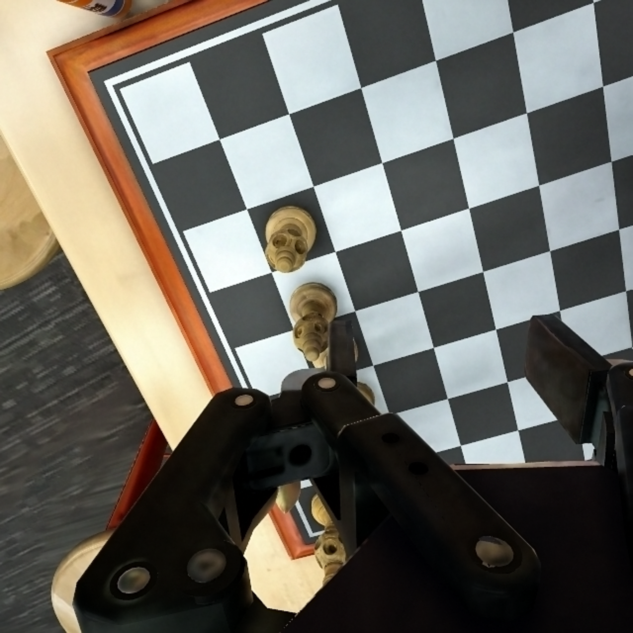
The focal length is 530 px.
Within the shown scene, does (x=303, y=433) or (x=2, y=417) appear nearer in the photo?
(x=303, y=433)

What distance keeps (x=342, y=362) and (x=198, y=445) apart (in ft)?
0.154

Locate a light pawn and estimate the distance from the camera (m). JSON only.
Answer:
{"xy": [284, 253], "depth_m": 0.247}

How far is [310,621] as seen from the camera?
0.232 ft

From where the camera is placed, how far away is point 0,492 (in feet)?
5.462

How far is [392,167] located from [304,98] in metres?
0.059

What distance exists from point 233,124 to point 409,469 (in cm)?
24.1

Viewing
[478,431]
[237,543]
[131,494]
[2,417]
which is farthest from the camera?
[2,417]

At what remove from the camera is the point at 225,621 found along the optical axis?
0.072 m

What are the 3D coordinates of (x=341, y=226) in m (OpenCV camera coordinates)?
(0.014, -0.051, 0.303)

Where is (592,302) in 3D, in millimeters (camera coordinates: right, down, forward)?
(167, -9, 321)

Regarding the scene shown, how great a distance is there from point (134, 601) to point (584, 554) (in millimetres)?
63

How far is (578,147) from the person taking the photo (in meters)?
0.285

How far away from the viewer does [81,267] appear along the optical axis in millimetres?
334

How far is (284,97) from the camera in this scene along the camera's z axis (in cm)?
27.6

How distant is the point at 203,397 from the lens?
37.2cm

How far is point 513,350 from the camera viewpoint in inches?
13.14
